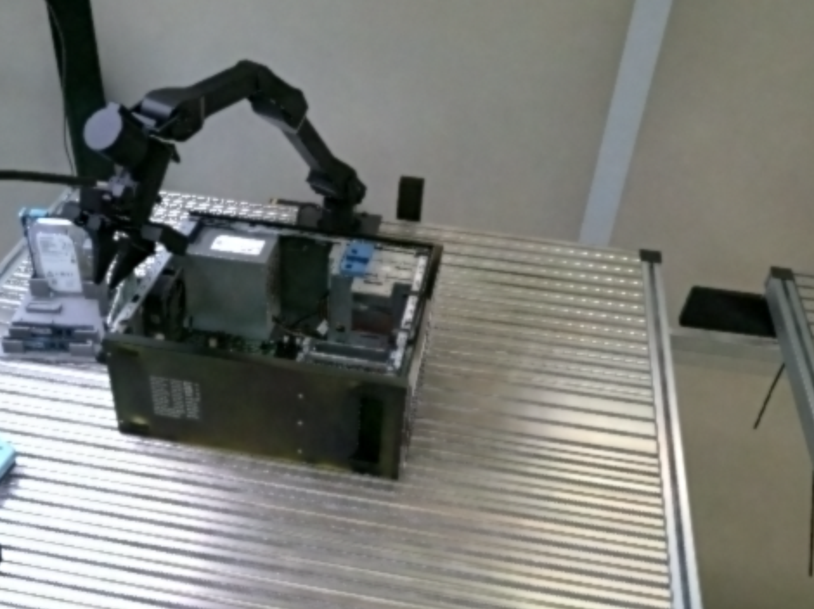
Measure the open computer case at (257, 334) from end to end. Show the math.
Actual size ≈ 43.1 cm
Edge pixels: (120, 311), (425, 363)
Size in the image = √((425 − 120)² + (363 − 311)²) = 309 px
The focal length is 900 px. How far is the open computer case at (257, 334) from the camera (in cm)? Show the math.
Depth = focal length × actual size ÷ size in the image = 900 × 43.1 ÷ 309 = 125.5 cm
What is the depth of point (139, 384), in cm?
125.2
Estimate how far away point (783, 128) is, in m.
2.266
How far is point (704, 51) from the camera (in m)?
2.184
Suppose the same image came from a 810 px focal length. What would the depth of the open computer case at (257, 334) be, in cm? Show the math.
Depth = focal length × actual size ÷ size in the image = 810 × 43.1 ÷ 309 = 113.0 cm
